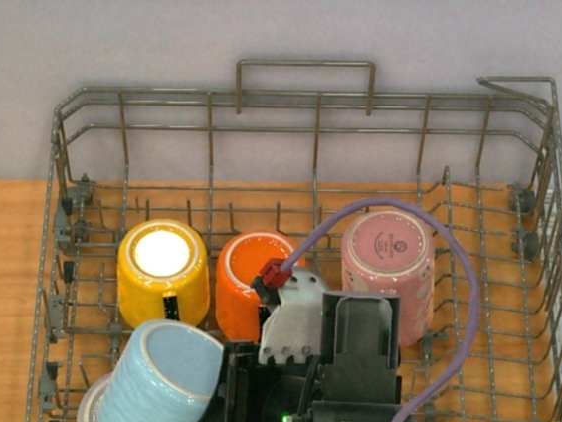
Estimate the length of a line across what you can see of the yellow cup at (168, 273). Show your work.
Actual span: about 8.5 cm
Edge pixels: (117, 275), (207, 272)
Apparent span = sqrt((207 - 117)^2 + (275 - 272)^2) = 90 px
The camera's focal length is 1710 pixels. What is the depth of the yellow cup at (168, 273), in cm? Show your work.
Distance = focal length * actual span / apparent span = 1710 * 8.5 / 90 = 161.5 cm
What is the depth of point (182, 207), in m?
1.753
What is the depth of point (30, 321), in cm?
171.9
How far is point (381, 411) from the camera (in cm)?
115.8
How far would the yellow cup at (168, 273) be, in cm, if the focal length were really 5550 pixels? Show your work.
Distance = focal length * actual span / apparent span = 5550 * 8.5 / 90 = 524.2 cm
